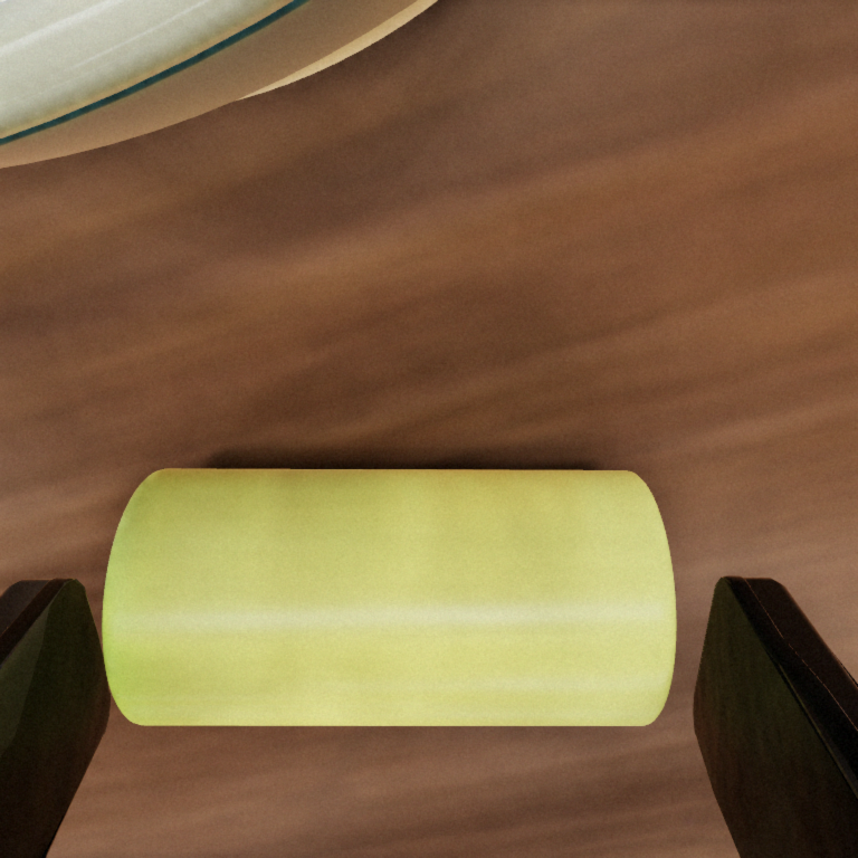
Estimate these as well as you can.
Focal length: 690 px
the spot at (642, 461) left or right of hand ... right
the spot at (549, 277) L/R of the fingertips ... right
the spot at (505, 175) left-right relation to gripper ... right
